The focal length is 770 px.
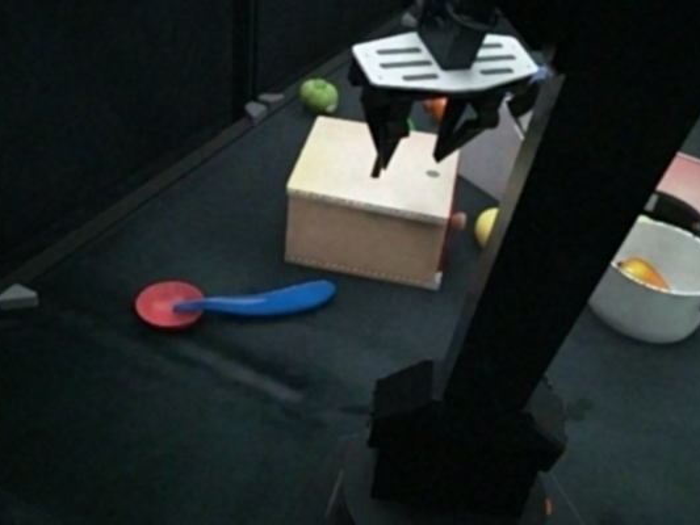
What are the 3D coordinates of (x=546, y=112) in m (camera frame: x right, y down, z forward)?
(0.057, -0.044, 0.225)

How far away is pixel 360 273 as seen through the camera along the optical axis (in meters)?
0.729

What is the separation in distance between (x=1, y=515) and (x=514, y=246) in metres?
0.393

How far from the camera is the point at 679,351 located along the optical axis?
0.693m

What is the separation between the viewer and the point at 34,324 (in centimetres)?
63.6

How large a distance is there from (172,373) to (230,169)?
1.035 ft

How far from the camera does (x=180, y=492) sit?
0.523m

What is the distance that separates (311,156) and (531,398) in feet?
1.337

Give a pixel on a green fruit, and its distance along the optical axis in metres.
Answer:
(322, 104), 0.972 metres

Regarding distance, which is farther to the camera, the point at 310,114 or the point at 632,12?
the point at 310,114

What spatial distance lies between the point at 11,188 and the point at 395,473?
50.0cm

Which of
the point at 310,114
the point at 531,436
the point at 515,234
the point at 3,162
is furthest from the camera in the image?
the point at 310,114

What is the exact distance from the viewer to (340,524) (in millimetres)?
456

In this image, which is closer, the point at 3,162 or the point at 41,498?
the point at 41,498

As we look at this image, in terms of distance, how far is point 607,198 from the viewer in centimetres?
24.6

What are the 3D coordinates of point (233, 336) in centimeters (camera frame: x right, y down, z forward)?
(-9.8, 6.2, 64.9)

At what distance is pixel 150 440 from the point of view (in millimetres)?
555

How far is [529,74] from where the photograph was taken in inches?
23.98
